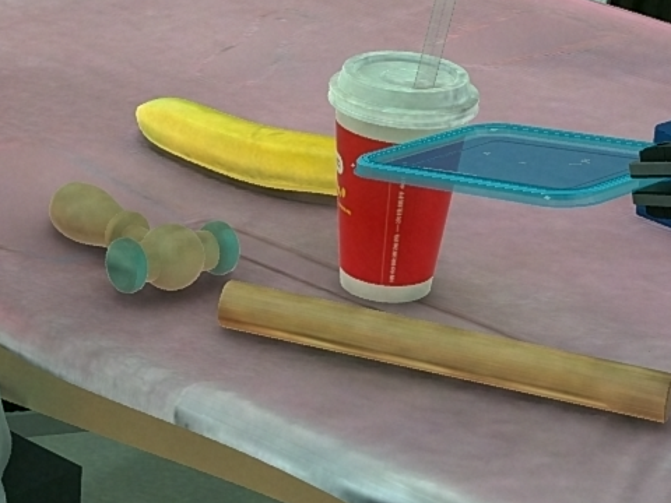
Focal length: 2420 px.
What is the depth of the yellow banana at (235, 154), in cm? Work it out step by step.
True size ≈ 3.6 cm
Edges: (230, 176), (244, 120)
Apparent size = sqrt((244 - 230)^2 + (176 - 120)^2) = 58 px
Distance = focal length * true size / apparent size = 2420 * 3.6 / 58 = 150.2 cm
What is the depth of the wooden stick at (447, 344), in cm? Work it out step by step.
True size ≈ 2.5 cm
Edges: (441, 374), (451, 326)
Apparent size = sqrt((451 - 441)^2 + (374 - 326)^2) = 49 px
Distance = focal length * true size / apparent size = 2420 * 2.5 / 49 = 123.5 cm
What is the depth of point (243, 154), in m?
1.47
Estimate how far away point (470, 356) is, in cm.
124.3
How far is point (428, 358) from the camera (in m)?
1.25
